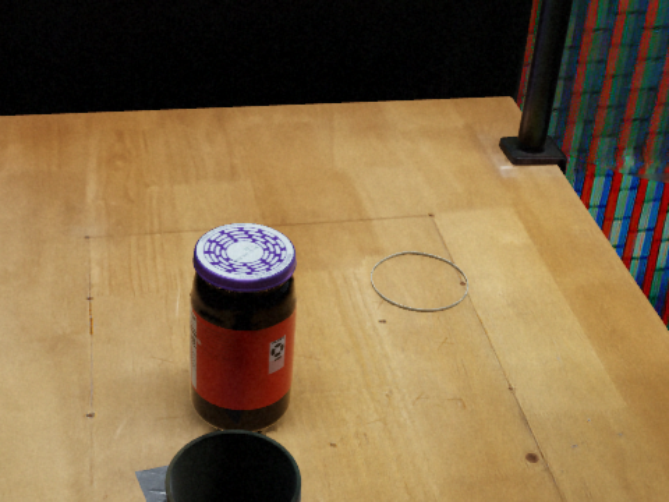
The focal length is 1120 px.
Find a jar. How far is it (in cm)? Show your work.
Location: (226, 375)
Edge pixels: (189, 349), (294, 354)
Size in the image = √((294 − 189)² + (354 − 349)²) = 105 px
Actual size ≈ 7.0 cm
Distance = focal length × actual size / size in the image = 1120 × 7.0 / 105 = 74.7 cm
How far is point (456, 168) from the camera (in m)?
1.063
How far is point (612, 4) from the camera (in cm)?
140.9
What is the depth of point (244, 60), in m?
1.231
